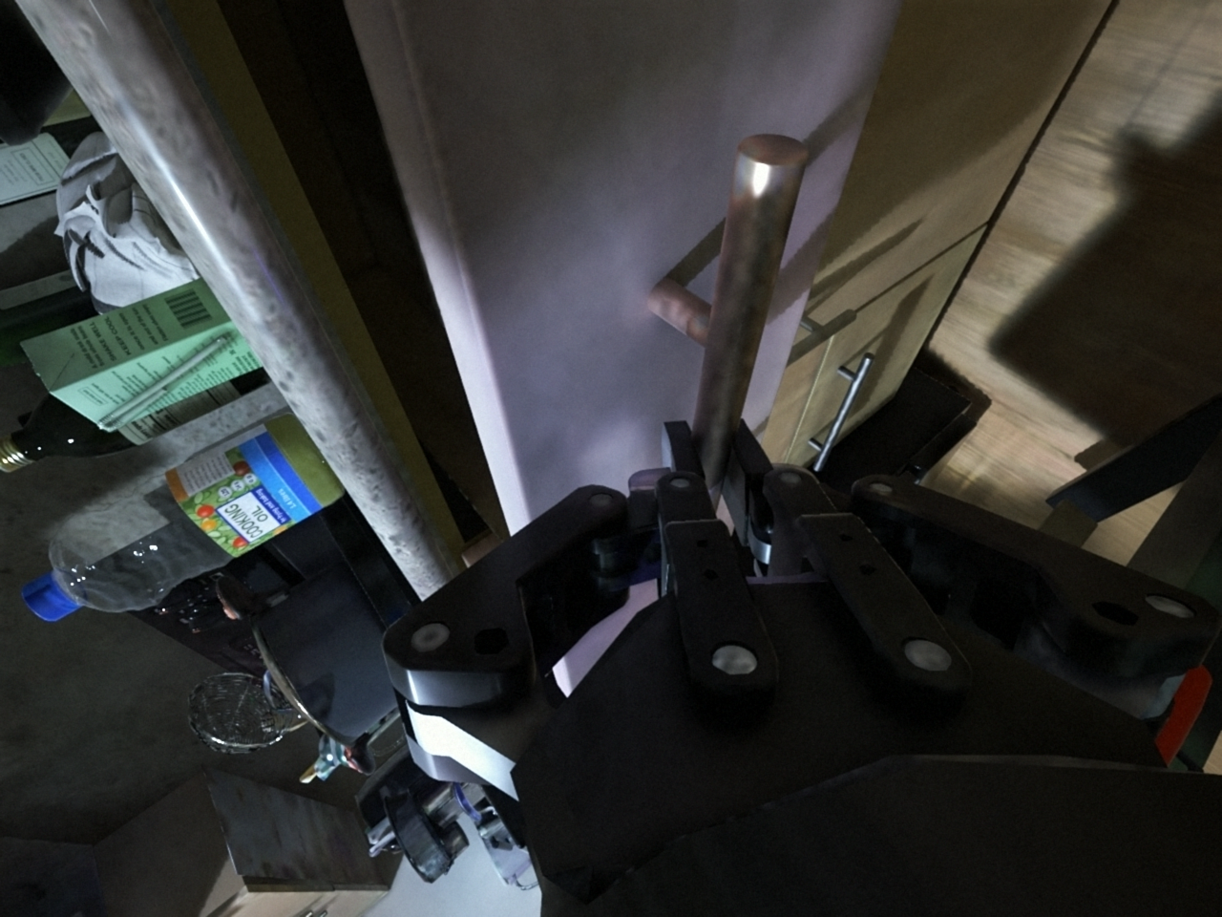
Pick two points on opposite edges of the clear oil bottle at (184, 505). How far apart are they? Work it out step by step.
Actual size: about 11.0 cm
Endpoints: (167, 471), (215, 568)
Size in the image = sqrt((215 - 167)^2 + (568 - 471)^2) = 108 px
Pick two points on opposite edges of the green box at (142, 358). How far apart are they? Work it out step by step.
Actual size: about 7.1 cm
Endpoints: (120, 307), (164, 406)
Size in the image = sqrt((164 - 120)^2 + (406 - 307)^2) = 108 px
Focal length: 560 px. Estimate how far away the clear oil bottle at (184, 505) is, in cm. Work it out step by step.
Depth = focal length * actual size / size in the image = 560 * 11.0 / 108 = 57.0 cm
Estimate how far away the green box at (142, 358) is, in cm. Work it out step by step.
Depth = focal length * actual size / size in the image = 560 * 7.1 / 108 = 36.8 cm
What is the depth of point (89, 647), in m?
0.902
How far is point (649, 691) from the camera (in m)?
0.079
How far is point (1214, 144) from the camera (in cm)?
57.9
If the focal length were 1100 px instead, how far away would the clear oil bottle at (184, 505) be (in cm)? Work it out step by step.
Depth = focal length * actual size / size in the image = 1100 * 11.0 / 108 = 112.0 cm
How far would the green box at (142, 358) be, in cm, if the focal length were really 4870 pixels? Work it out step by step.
Depth = focal length * actual size / size in the image = 4870 * 7.1 / 108 = 320.2 cm
